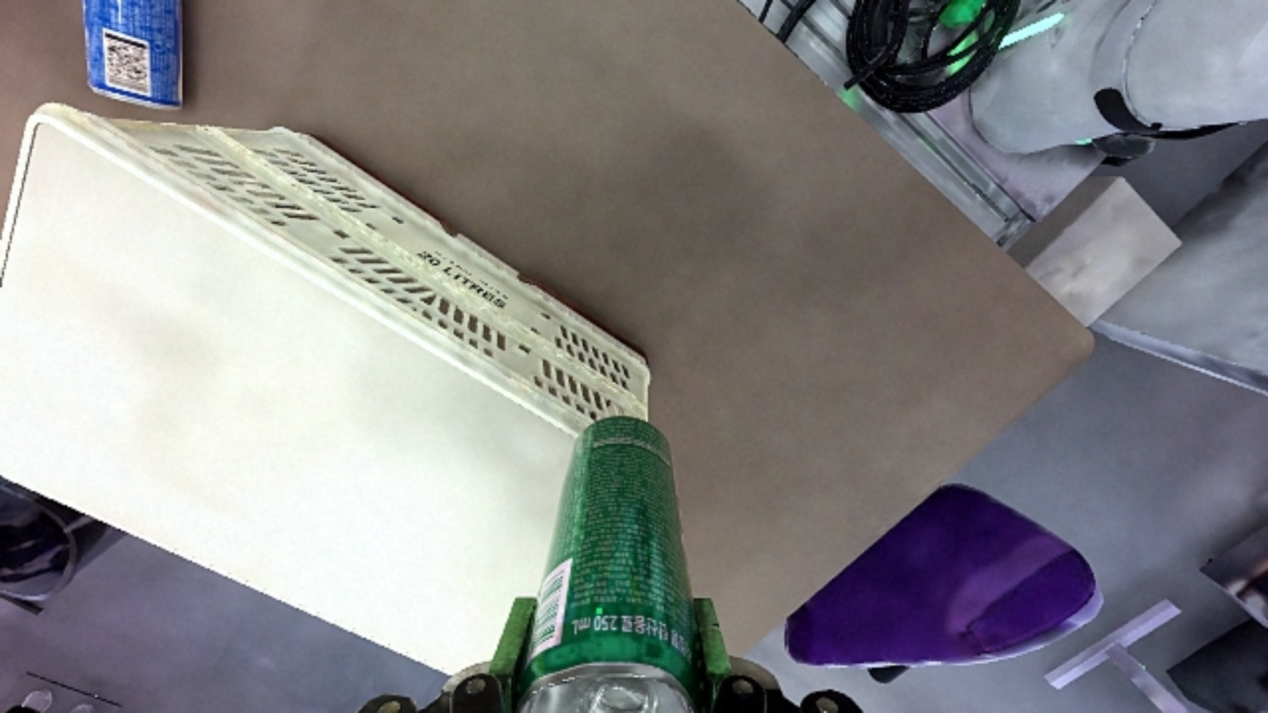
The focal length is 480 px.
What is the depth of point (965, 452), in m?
0.547
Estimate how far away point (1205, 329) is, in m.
1.103
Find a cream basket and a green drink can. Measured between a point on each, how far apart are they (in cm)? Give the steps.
Cream basket: at (262, 454), depth ≈ 30.1 cm
Green drink can: at (631, 529), depth ≈ 15.7 cm
Gap across the image ≈ 23.4 cm
Depth gap = 30.1 − 15.7 = 14.4 cm
Distance = √(gap across the image² + depth gap²) = √(23.4² + 14.4²) = 27.5 cm
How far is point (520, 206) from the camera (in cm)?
44.9
